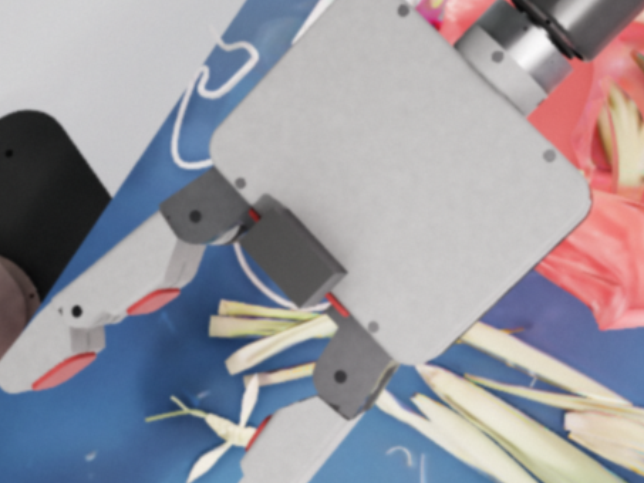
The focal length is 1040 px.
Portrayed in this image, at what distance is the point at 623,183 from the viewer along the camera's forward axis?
0.814 metres

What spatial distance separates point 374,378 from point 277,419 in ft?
0.163

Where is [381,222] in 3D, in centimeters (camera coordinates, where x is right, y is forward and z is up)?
(2.6, 45.8, 0.8)

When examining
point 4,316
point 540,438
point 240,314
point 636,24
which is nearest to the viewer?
point 540,438

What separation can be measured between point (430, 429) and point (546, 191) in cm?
35.7

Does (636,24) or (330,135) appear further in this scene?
(636,24)

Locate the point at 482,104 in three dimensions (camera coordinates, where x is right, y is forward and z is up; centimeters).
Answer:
(6.8, 44.6, 5.8)

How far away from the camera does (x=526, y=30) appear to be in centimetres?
43.9

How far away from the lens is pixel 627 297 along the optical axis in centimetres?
66.8

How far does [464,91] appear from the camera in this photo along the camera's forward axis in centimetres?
44.8

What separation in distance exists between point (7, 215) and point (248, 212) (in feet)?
3.333

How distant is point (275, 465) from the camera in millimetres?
472

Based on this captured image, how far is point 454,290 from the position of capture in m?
0.448

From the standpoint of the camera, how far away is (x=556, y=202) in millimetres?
436

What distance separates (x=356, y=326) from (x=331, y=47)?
12.4 centimetres

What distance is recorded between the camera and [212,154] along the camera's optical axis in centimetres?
48.1

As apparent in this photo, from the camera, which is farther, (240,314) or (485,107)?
(240,314)
